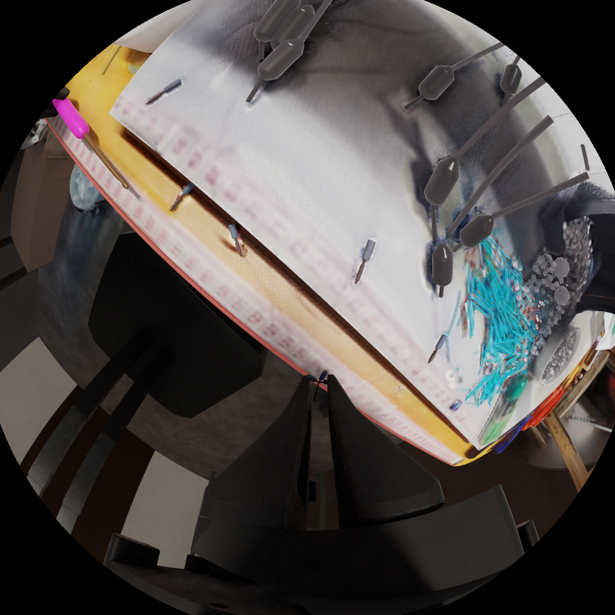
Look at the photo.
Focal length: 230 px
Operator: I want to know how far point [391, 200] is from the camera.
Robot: 68 mm
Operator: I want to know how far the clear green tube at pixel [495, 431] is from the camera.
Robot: 123 mm
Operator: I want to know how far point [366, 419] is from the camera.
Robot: 65 mm
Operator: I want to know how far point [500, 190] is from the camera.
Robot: 60 mm
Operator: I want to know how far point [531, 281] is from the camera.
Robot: 73 mm
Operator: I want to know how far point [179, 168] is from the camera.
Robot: 63 mm
